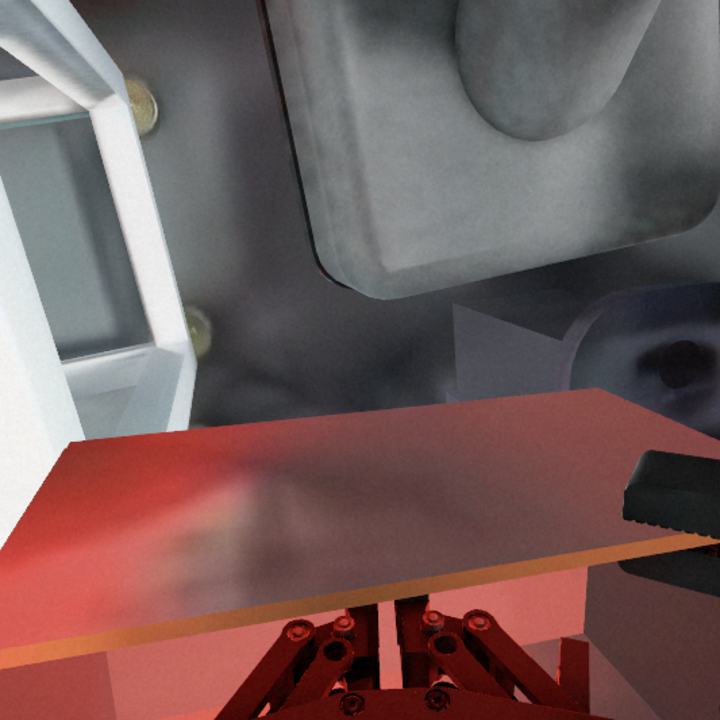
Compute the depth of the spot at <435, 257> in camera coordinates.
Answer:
About 67.0 cm.
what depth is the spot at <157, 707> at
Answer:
About 18.2 cm.
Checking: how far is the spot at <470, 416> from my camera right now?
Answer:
About 17.2 cm.
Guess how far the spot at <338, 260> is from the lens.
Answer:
About 67.8 cm.
